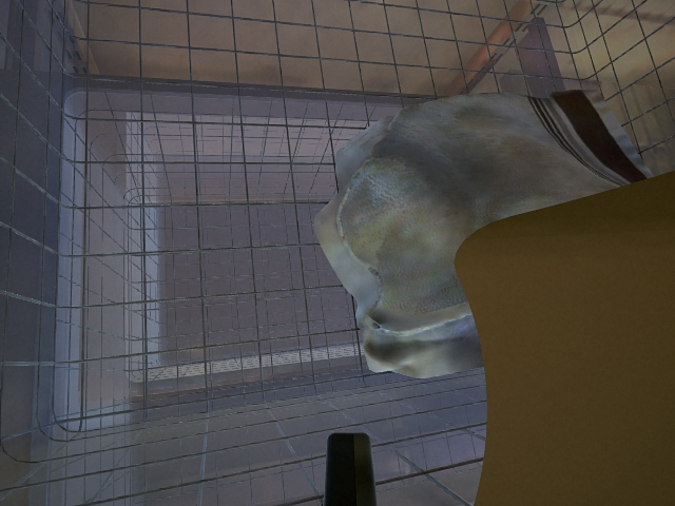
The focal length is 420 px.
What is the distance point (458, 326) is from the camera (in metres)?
0.272

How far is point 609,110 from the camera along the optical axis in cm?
38.8

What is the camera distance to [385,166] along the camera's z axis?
0.862 ft

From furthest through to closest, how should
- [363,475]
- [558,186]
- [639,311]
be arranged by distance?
[558,186] > [363,475] > [639,311]

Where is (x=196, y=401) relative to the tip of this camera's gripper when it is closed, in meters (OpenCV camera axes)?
(-0.089, 0.038, 0.152)

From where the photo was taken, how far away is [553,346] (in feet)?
0.058

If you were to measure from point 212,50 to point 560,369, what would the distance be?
1.196ft

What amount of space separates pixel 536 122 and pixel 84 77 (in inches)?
14.03

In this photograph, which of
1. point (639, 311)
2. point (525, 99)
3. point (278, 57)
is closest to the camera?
point (639, 311)

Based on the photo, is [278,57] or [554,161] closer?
[554,161]

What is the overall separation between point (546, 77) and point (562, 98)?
4.3 centimetres

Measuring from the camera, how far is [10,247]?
0.664 feet

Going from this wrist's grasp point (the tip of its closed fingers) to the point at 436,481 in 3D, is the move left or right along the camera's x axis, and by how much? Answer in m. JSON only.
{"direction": "right", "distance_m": 0.027}

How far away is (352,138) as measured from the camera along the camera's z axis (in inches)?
13.12

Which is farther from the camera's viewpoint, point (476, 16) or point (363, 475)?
point (476, 16)

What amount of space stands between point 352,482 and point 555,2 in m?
0.538

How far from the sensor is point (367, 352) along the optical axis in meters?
0.267

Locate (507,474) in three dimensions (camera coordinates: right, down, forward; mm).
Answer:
(6, 8, 15)

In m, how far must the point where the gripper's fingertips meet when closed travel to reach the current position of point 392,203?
0.188

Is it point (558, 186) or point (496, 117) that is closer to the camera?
point (558, 186)

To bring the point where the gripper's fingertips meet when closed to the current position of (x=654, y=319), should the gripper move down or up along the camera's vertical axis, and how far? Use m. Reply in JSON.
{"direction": "up", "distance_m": 0.051}

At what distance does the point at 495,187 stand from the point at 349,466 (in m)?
0.234

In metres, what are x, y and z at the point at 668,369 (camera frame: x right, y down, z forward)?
(0.015, 0.005, 0.019)

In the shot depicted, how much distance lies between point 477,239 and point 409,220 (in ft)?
0.847

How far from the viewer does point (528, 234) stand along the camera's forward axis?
18mm

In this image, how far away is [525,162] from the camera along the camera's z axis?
28.3cm

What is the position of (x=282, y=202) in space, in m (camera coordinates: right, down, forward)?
(-0.041, -0.037, 0.308)
